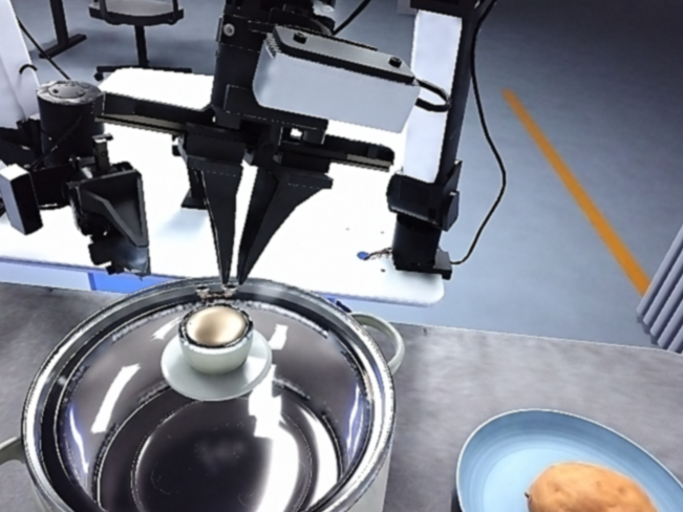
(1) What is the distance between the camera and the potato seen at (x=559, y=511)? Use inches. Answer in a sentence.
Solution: I'd say 16.2 inches.
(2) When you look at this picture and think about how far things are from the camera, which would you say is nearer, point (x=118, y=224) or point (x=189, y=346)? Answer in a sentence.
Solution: Point (x=189, y=346) is nearer the lens.
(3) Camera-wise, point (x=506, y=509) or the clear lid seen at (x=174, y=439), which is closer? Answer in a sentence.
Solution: It looks like the clear lid seen at (x=174, y=439) is nearer.
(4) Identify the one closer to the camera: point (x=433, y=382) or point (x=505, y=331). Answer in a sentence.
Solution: Point (x=433, y=382) is closer to the camera.
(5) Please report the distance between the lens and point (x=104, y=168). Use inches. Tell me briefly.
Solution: 20.1 inches from the camera.
